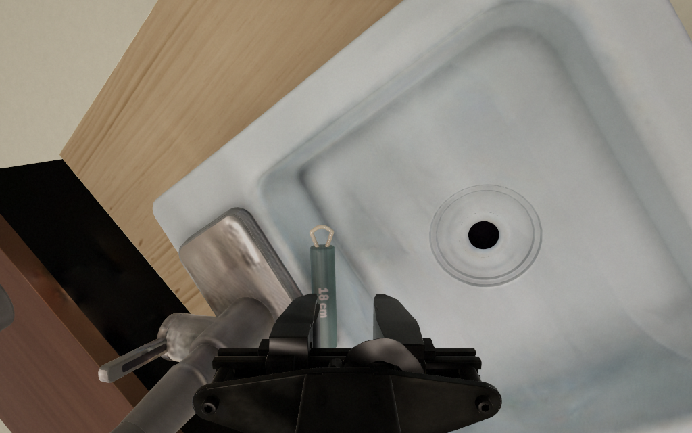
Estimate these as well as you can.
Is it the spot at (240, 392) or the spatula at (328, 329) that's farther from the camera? The spatula at (328, 329)
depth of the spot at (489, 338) 0.278 m
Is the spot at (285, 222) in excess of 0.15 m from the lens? Yes
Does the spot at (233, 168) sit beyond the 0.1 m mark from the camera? Yes
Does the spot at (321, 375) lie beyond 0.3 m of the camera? No
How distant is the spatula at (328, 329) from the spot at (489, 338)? 0.114 m
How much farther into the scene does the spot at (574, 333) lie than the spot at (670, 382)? 0.043 m
